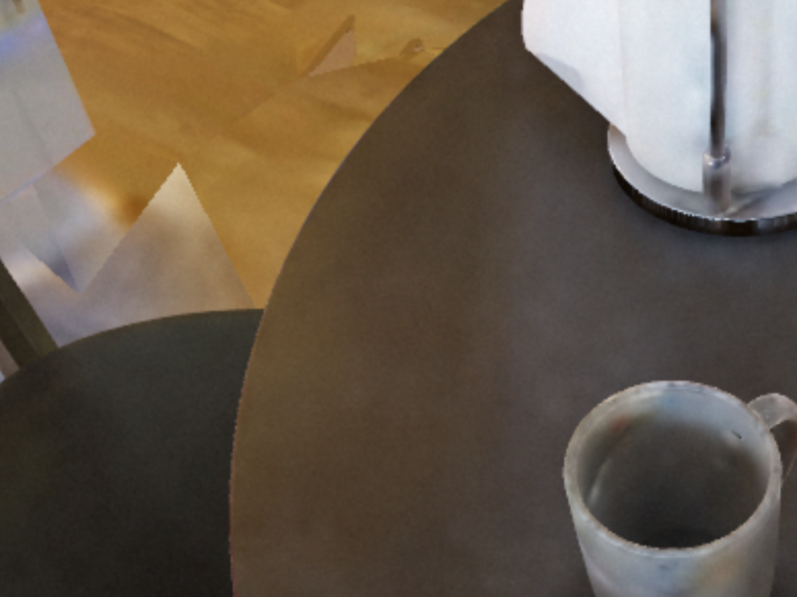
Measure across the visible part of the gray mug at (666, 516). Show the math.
True size ≈ 8.8 cm
Endpoints: (568, 496), (778, 539)
Size in the image = √((778 - 568)² + (539 - 496)²) = 214 px
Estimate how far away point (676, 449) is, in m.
0.607
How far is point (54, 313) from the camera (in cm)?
190.7
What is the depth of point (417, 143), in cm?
88.8
